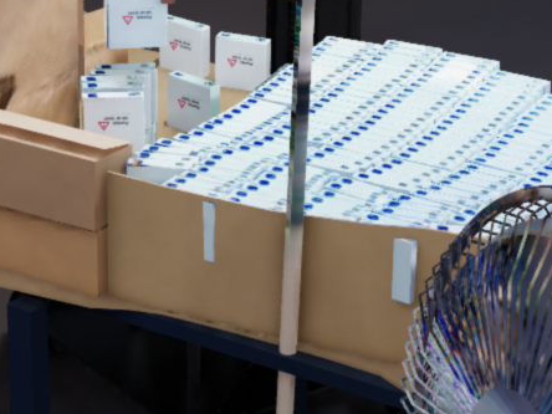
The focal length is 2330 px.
- What's the distance to the white box seen at 142,23 from the camera position (meters)?
= 3.30
- depth from camera for the brown cardboard seen at 250,294
[meters]
= 2.94
- Distance between the brown cardboard seen at 250,294 and point 456,110 please
[meters]
= 0.45
